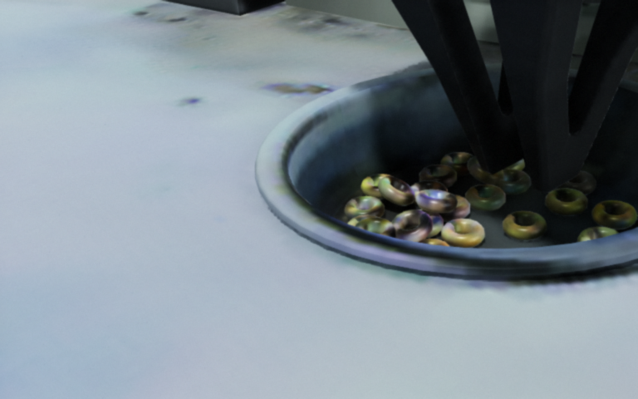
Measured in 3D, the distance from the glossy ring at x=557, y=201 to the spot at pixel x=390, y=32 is 11.5 cm.
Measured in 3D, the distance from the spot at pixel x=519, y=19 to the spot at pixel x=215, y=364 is 8.8 cm.
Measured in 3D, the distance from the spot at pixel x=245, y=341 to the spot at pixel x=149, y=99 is 13.7 cm.
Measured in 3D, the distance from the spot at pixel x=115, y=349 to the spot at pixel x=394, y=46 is 17.6 cm.
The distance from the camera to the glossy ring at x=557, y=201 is 21.5 cm.
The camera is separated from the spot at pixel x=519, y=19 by 15.7 cm.
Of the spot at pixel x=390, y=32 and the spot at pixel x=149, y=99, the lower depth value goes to the spot at pixel x=149, y=99.
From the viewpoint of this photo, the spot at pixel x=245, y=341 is 14.3 cm away.
